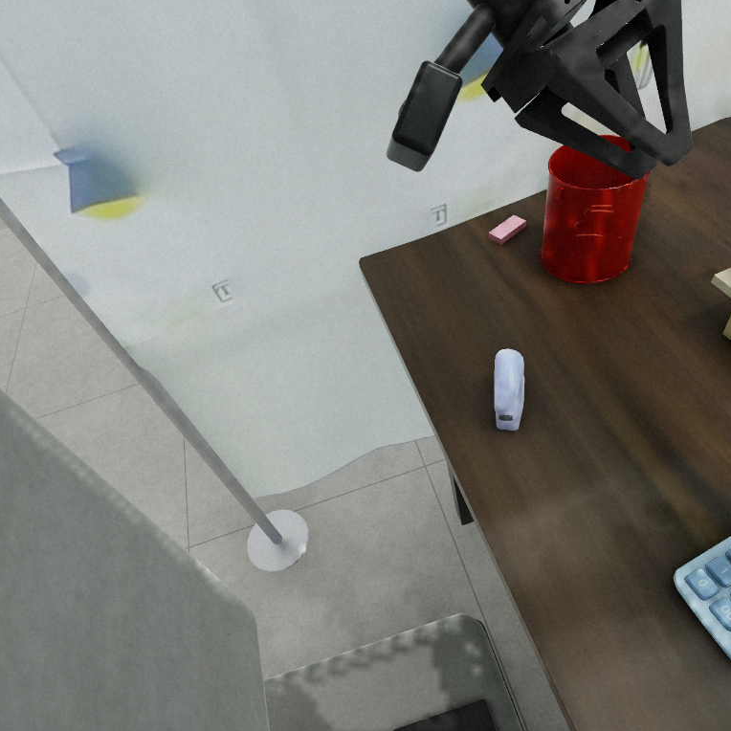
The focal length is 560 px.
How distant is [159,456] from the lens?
1.54m

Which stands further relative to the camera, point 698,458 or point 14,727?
point 698,458

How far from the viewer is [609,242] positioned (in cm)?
57.4

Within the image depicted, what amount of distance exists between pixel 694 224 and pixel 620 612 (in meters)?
0.46

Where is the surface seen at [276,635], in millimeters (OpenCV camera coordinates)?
(-185, 565, 1173)

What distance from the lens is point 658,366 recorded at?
0.53 meters

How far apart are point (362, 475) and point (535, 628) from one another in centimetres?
97.3

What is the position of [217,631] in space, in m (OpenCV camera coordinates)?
(-0.070, 0.126, 0.266)

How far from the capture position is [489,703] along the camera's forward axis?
0.85 meters

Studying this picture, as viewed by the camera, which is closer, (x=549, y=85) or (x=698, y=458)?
(x=549, y=85)

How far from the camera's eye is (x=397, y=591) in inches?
46.41

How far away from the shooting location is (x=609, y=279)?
615 mm

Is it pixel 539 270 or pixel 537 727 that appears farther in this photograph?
pixel 537 727

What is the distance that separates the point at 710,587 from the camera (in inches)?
15.48

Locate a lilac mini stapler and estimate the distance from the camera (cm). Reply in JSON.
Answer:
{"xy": [513, 363], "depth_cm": 51.9}

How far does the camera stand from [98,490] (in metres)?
0.20

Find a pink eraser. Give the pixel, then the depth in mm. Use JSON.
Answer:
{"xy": [508, 230], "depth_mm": 688}

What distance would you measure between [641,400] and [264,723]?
408mm

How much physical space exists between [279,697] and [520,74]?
0.96m
